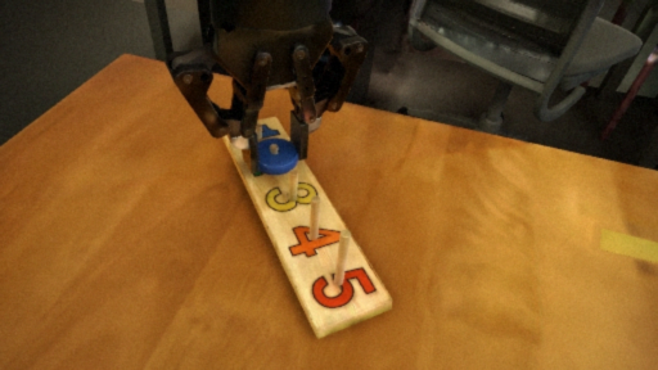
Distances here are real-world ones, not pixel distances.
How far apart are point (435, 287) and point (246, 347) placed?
13.5cm

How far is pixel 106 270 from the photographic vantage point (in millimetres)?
304

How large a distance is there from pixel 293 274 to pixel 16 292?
0.178 m

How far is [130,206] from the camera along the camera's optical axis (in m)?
0.346

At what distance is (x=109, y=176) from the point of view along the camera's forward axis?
368 mm

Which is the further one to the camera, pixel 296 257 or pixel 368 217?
pixel 368 217

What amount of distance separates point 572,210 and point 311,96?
0.797 feet

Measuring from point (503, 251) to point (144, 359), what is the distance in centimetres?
26.0

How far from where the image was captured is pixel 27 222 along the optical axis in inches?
12.89

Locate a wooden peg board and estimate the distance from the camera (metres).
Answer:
[292,228], 0.327 metres

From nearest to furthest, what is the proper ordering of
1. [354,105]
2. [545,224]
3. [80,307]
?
[80,307] < [545,224] < [354,105]

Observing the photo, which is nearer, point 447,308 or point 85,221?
point 447,308

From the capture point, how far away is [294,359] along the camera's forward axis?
269mm

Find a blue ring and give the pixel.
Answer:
(283, 159)

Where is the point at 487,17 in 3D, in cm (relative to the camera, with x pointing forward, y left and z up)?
(113.7, -40.5, 42.8)

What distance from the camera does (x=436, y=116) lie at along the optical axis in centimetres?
163.0

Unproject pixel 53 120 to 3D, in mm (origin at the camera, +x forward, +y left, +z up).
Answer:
(415, 256, 60)

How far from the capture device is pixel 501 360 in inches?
10.96

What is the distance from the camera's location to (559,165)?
0.423 metres
